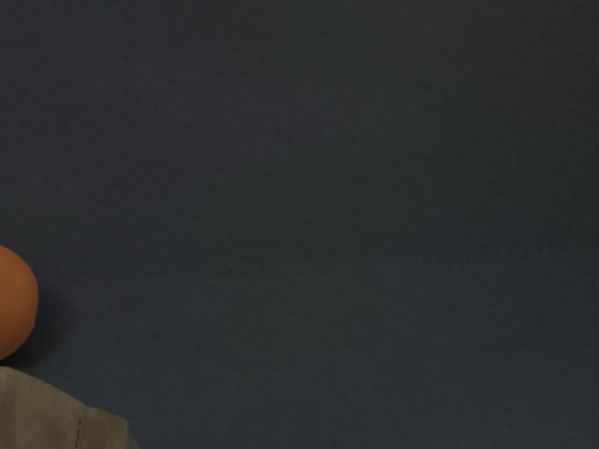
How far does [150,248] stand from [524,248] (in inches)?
8.82

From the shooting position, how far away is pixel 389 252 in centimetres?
106.7

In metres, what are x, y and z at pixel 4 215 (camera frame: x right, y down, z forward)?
(-0.180, -0.005, 1.064)

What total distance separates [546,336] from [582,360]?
25 mm

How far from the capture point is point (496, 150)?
45.36 inches

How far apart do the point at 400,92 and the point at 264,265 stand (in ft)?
0.671

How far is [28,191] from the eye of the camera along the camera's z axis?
108.3 centimetres

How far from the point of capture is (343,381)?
98.0 cm

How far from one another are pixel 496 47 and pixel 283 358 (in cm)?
35.3

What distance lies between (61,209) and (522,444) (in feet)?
1.031

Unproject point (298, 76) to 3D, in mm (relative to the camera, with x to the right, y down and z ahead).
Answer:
(-1, -100, 1199)

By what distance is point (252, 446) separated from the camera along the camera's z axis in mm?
937

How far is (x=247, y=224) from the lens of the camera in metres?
1.076

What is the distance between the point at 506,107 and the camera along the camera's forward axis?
46.82 inches

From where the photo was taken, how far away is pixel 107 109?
3.789ft

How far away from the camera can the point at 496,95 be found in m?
1.199

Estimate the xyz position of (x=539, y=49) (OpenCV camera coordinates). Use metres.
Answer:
(0.165, -0.122, 1.245)
